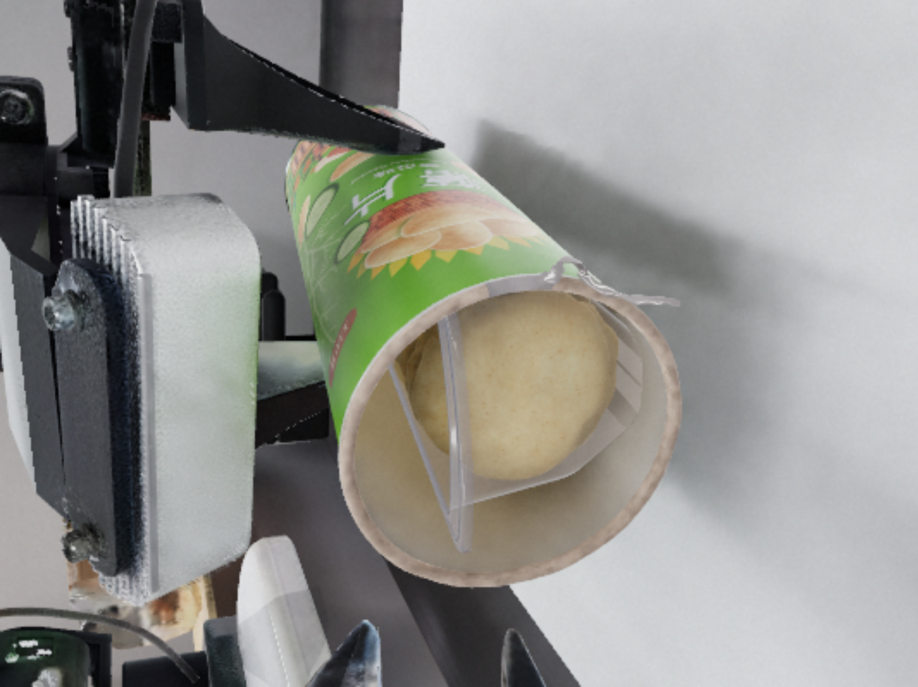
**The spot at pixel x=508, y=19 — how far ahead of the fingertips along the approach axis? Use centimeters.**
24.2 cm

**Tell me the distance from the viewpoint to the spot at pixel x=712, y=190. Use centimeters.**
19.8 cm

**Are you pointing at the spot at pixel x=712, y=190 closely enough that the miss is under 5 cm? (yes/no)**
No

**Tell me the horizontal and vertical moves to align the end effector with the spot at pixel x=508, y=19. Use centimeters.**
Right: 0.7 cm, then up: 6.5 cm

